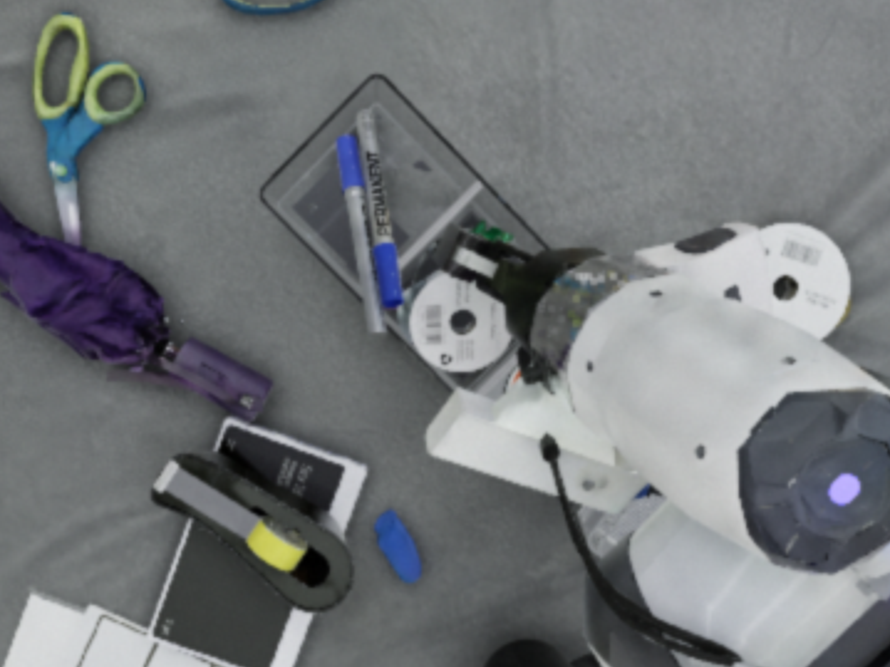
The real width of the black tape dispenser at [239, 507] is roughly 6.3 cm.
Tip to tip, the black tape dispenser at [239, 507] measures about 15.8 cm.
